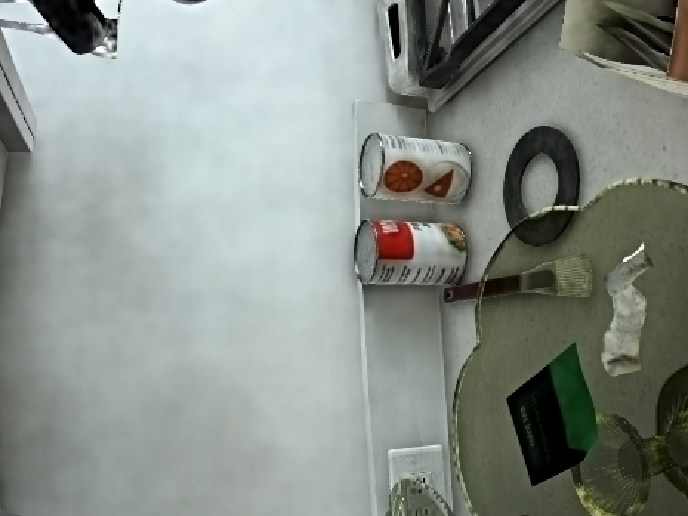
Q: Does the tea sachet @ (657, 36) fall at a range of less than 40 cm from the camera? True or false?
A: true
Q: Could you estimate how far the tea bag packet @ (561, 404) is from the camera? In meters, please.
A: Maybe 0.295 m.
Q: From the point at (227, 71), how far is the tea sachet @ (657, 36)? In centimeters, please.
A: Around 54.4 cm.
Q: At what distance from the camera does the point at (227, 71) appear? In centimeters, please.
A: Its depth is about 68.0 cm.
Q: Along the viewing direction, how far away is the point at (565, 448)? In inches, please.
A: 11.3 in or so.
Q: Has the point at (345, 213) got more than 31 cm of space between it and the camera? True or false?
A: true
